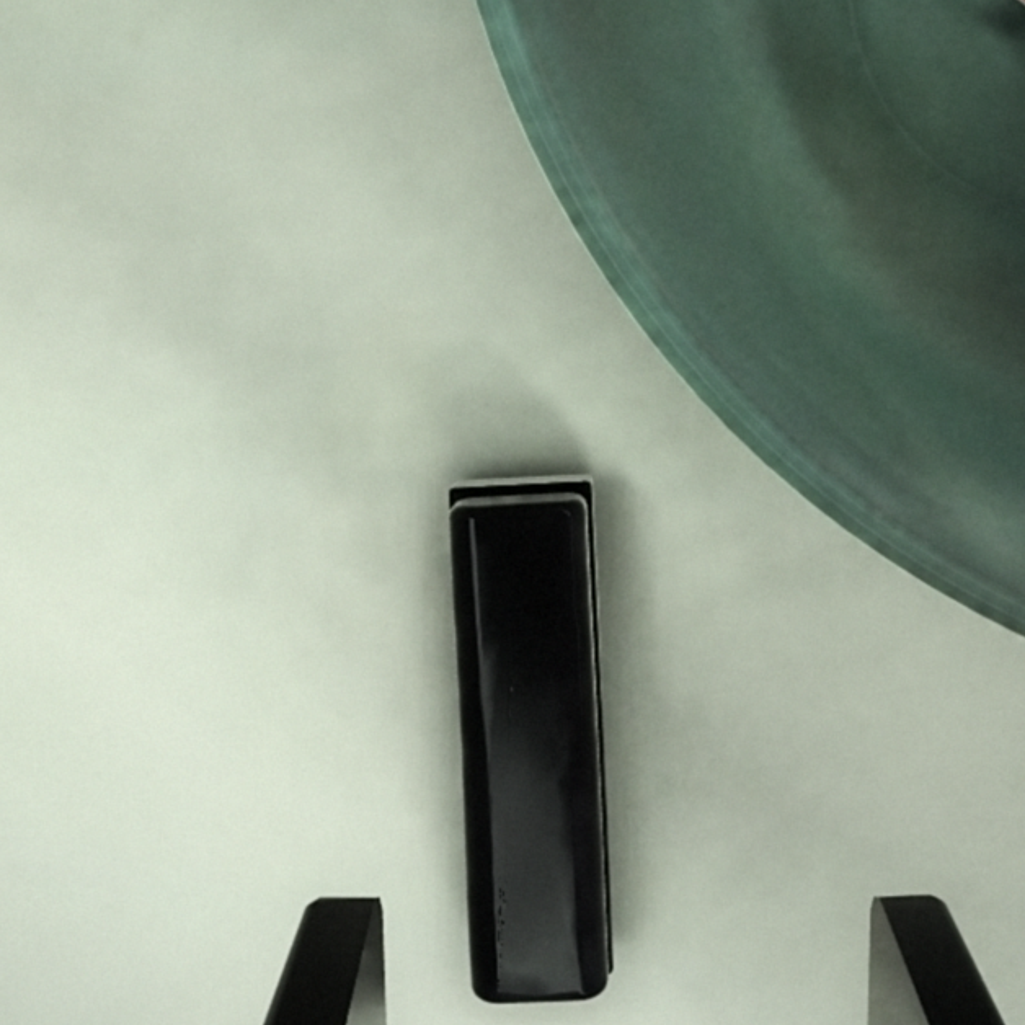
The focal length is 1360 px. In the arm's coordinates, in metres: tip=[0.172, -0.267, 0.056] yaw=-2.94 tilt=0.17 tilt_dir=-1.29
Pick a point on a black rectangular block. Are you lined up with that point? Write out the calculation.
Black rectangular block: at (523, 611)
Spot straight below the gripper: (609, 757)
Error right in the picture ≈ -0.011 m
Error up in the picture ≈ 0.026 m
Picture right, in the arm's axes = (cos(yaw), sin(yaw)) = (cos(-2.94), sin(-2.94)) = (-0.980, -0.200)
Picture up, in the arm's axes = (-sin(yaw), cos(yaw)) = (0.200, -0.980)
Move = error right * picture right + error up * picture up = -0.011 * (-0.980, -0.200) + 0.026 * (0.200, -0.980) = (0.016, -0.023) m
Goal = tip + move = (0.172, -0.267) + (0.016, -0.023) = (0.188, -0.290) m
Length of the move = sqrt(0.016^2 + (-0.023)^2) = 0.028 m
Lined up (within 0.02 m)? 0.028 >= 0.02, so no
